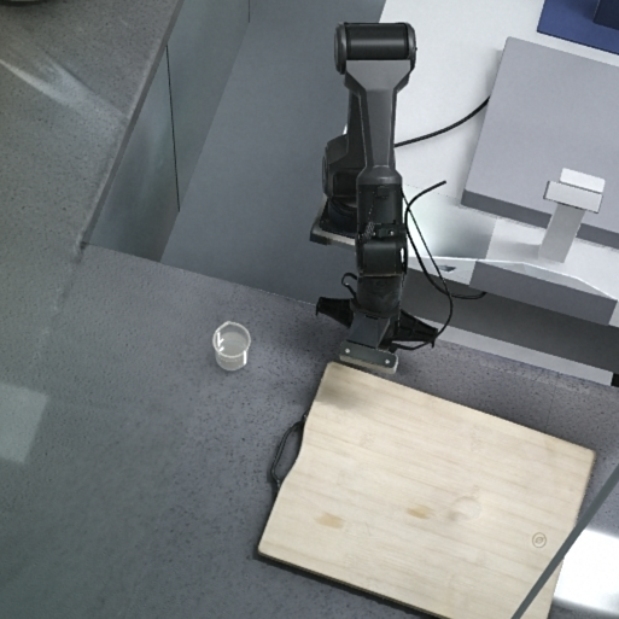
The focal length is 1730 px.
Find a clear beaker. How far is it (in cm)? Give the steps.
Location: (231, 357)
Endpoints: (213, 343), (248, 348)
Apparent span = √((248 - 213)² + (348 - 343)²) = 35 px
Actual span ≈ 4.6 cm
Depth = focal length × actual span / apparent span = 1730 × 4.6 / 35 = 227.4 cm
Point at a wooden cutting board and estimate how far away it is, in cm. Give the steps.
Location: (346, 500)
Endpoints: (387, 599), (455, 403)
Apparent span = √((455 - 387)² + (599 - 403)²) = 207 px
Actual span ≈ 27.6 cm
Depth = focal length × actual span / apparent span = 1730 × 27.6 / 207 = 230.7 cm
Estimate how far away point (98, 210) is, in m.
2.393
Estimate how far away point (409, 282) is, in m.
2.863
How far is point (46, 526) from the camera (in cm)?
219.2
